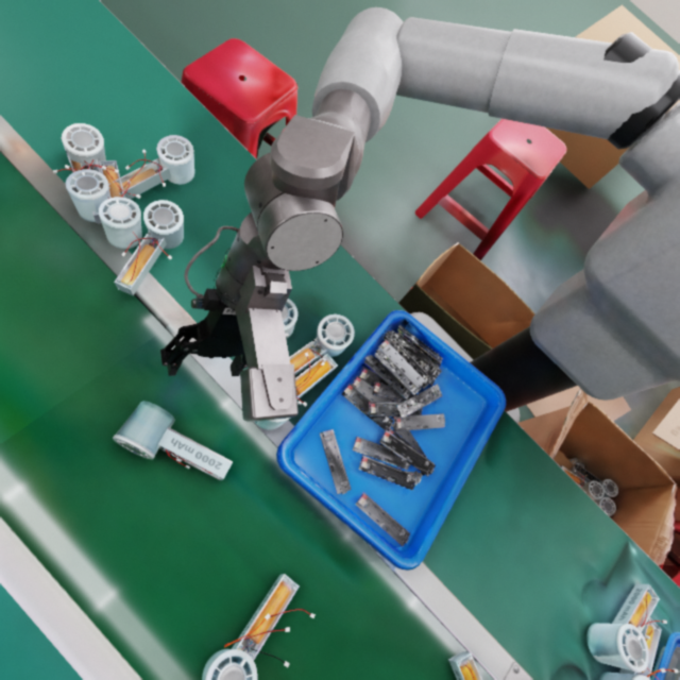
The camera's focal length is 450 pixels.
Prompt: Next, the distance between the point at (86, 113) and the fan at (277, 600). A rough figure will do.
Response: 85 cm.

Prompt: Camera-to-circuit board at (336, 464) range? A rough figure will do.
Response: 67 cm.

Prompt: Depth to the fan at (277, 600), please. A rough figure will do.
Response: 58 cm.

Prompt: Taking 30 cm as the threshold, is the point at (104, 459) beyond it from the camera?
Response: Yep.

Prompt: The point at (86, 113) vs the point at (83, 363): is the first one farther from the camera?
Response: Yep.

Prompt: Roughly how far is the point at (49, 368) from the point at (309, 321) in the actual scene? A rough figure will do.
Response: 39 cm.

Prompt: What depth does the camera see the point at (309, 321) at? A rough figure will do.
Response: 77 cm.

